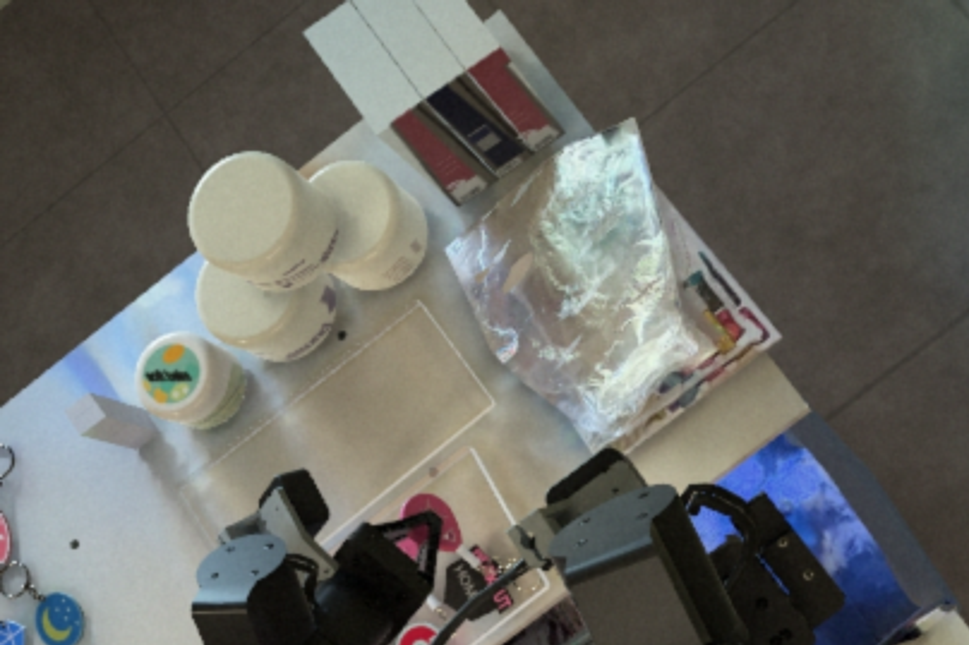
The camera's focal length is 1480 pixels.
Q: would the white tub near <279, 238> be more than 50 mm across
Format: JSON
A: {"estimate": true}
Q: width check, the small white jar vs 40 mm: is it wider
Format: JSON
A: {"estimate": true}
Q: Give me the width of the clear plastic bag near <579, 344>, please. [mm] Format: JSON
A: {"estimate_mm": 157}
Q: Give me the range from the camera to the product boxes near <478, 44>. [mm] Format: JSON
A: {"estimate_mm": 1011}
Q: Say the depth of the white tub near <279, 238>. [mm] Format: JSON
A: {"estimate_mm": 1051}
